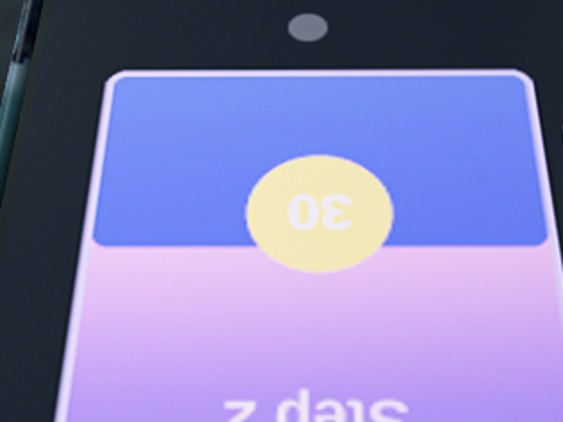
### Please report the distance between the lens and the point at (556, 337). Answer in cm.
The camera is 11.8 centimetres from the point at (556, 337).

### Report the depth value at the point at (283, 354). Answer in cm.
11.8 centimetres from the camera.

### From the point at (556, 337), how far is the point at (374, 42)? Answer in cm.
4.9 centimetres

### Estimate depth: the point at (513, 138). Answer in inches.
Depth: 5.3 inches.

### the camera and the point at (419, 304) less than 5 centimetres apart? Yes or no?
No

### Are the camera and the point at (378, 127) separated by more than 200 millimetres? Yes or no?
No

